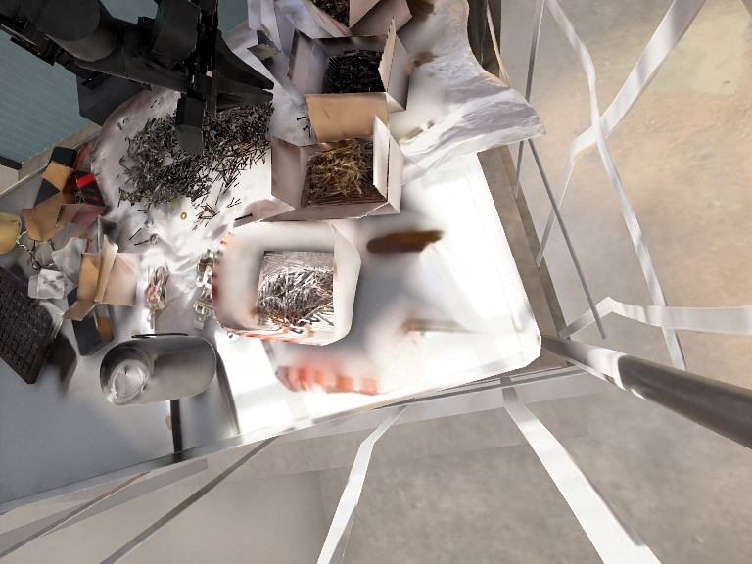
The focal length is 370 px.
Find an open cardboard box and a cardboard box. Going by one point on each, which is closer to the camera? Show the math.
Open cardboard box: at (120, 273), depth ≈ 58.6 cm
Cardboard box: at (287, 182), depth ≈ 44.1 cm
Comparison: 44.1 < 58.6
Closer to the camera: cardboard box
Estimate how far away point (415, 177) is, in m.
0.464
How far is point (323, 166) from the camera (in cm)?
45.1
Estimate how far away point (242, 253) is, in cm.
50.3
